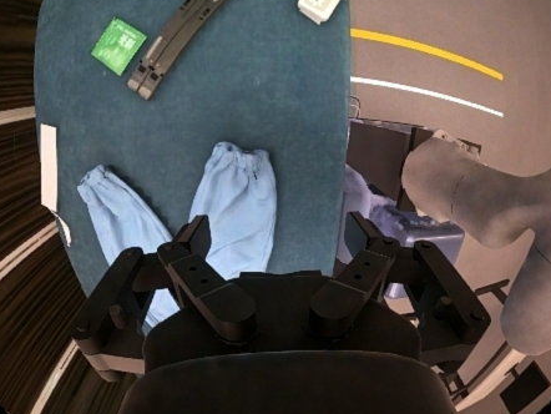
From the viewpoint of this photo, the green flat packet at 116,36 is 307 millimeters away.
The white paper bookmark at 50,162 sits 395 millimeters from the camera.
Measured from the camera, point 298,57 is 358 millimeters away.
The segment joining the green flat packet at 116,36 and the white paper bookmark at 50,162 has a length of 327 millimeters.
